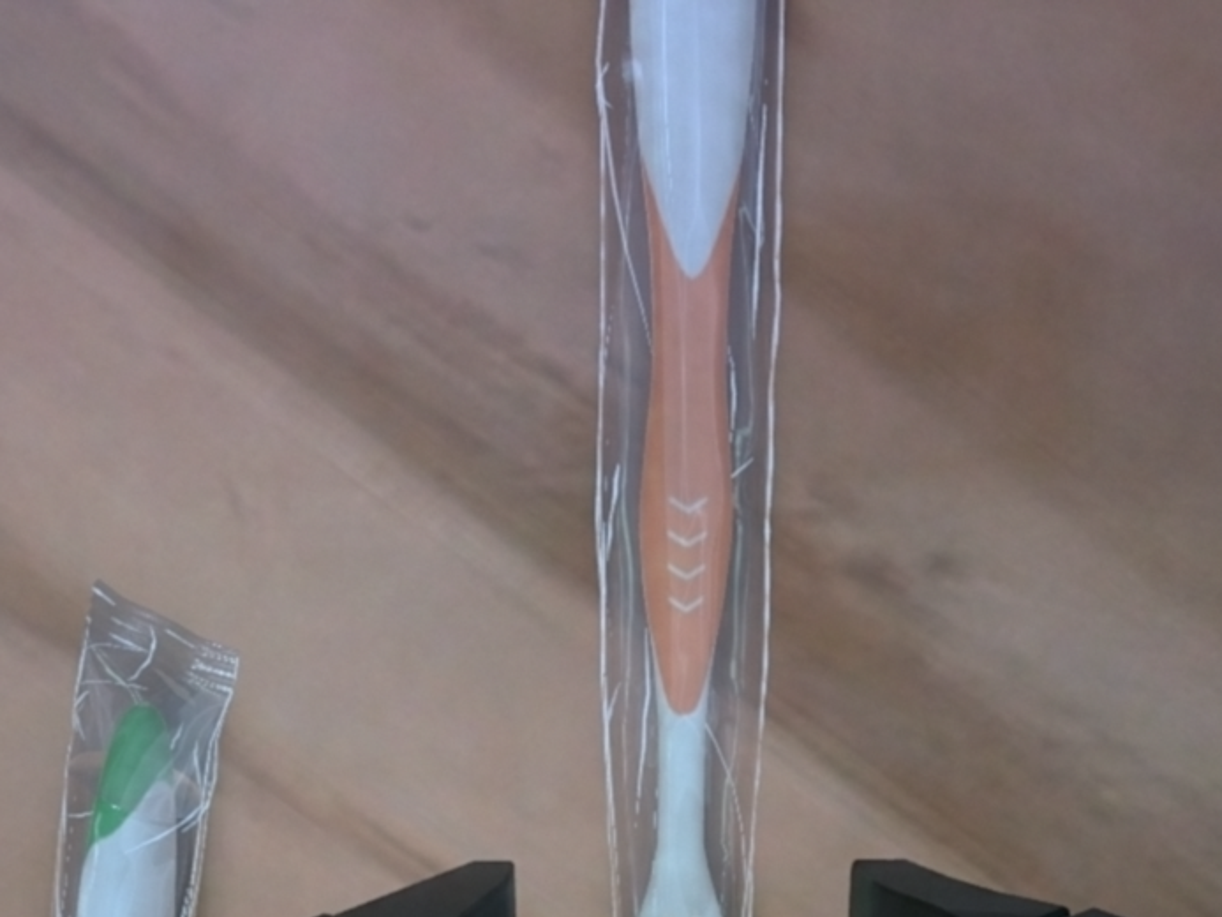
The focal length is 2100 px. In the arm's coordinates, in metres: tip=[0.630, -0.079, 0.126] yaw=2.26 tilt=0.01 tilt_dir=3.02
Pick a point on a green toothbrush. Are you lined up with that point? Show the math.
Green toothbrush: pixel (168, 773)
Where the gripper would land: (661, 651)
Offset right in the image: about -0.061 m
Offset up in the image: about -0.014 m
Image right, in the arm's axes = (cos(yaw), sin(yaw)) = (cos(2.26), sin(2.26)) = (-0.636, 0.772)
Image up, in the arm's axes = (-sin(yaw), cos(yaw)) = (-0.772, -0.636)
Move = offset right * image right + offset up * image up = -0.061 * (-0.636, 0.772) + (-0.014) * (-0.772, -0.636) = (0.050, -0.038) m
Goal = tip + move = (0.630, -0.079) + (0.050, -0.038) = (0.680, -0.117) m
Distance to move = sqrt(0.050^2 + (-0.038)^2) = 0.063 m
Lined up (within 0.02 m)? 0.063 >= 0.02, so no
